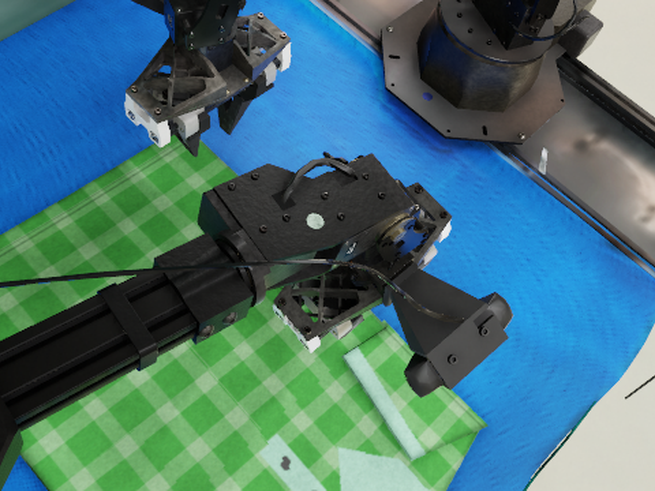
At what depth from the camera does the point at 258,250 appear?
0.416 meters

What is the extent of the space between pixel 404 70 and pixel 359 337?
1.006 feet

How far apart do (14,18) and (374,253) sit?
501 millimetres

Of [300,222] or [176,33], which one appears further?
[176,33]

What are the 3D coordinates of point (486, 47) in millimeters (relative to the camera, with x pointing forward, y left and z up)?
(749, -158, 197)

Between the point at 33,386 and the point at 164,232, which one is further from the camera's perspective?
the point at 164,232

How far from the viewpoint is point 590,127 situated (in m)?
0.873

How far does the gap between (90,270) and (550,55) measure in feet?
1.829

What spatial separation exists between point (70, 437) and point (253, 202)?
29.2 cm

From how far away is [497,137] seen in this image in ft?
2.598

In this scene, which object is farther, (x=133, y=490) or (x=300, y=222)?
(x=133, y=490)

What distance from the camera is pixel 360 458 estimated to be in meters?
0.632

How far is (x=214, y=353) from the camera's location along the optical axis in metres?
0.656

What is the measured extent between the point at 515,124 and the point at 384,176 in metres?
0.384

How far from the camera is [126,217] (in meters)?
0.706

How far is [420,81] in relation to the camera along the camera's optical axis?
32.01 inches

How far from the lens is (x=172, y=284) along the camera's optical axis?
401 mm

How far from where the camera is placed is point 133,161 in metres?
0.737

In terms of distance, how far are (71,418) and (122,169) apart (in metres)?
0.241

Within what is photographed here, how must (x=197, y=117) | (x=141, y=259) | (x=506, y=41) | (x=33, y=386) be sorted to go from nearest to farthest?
(x=33, y=386) → (x=197, y=117) → (x=141, y=259) → (x=506, y=41)

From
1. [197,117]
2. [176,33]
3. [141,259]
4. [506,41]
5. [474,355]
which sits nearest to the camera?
[474,355]

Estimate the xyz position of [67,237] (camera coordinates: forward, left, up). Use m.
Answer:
(0.686, 0.232, 0.007)

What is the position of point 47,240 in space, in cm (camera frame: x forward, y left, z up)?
(68.1, 24.8, 0.4)
